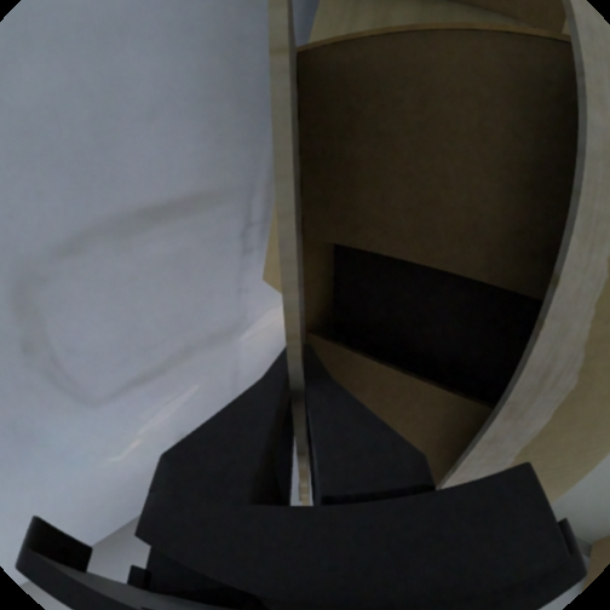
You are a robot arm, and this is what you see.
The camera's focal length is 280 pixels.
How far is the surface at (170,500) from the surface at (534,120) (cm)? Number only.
15.5
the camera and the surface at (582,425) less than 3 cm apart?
no
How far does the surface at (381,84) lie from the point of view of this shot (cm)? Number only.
9.9
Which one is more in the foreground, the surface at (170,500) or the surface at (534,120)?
surface at (170,500)
